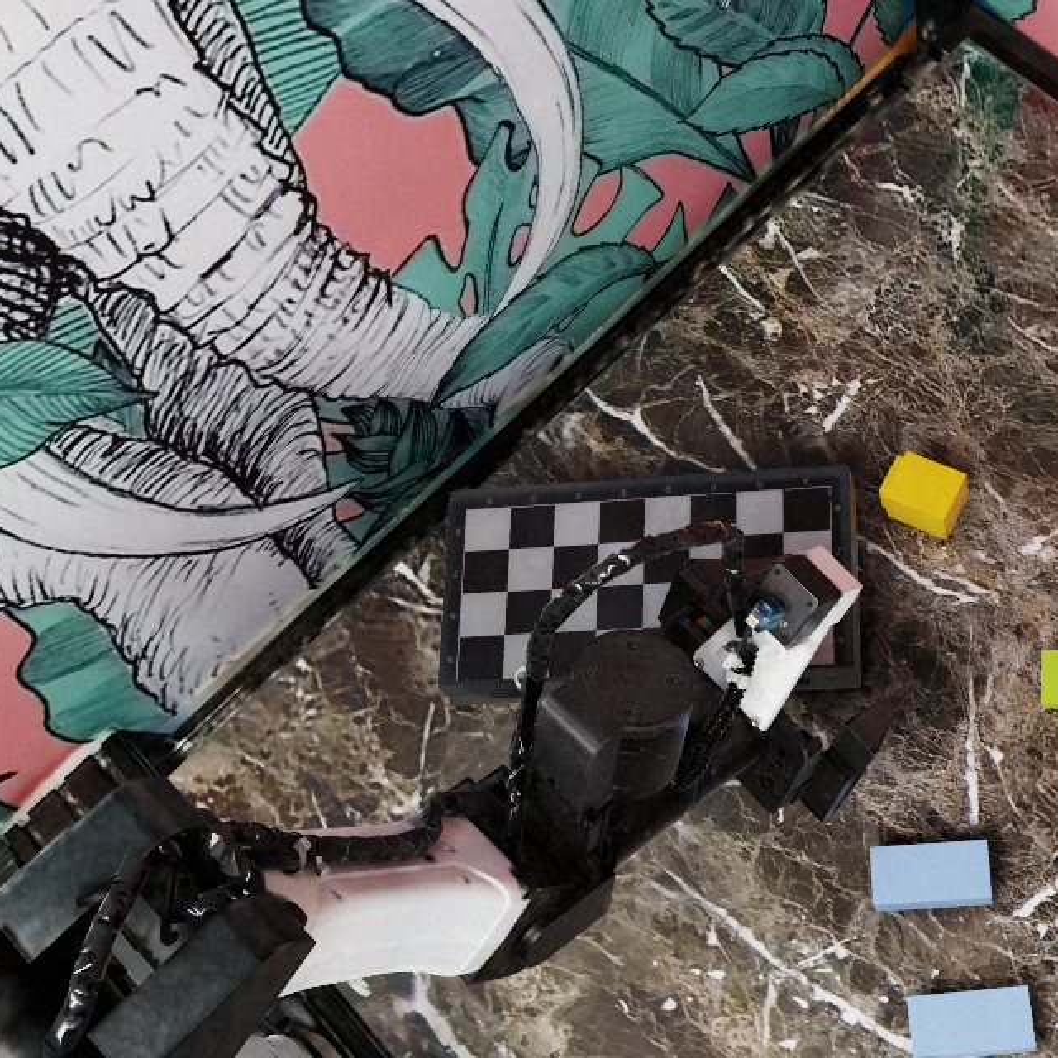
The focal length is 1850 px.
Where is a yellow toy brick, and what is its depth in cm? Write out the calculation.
Location: (941, 493)
Endpoints: (884, 477), (961, 509)
Span in the image = √((961 - 884)² + (509 - 477)²) = 83 px
True span ≈ 5.1 cm
Distance = focal length × true span / span in the image = 1850 × 5.1 / 83 = 113.7 cm
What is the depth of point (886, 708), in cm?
95.3
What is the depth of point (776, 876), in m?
1.034
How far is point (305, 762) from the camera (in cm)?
111.3
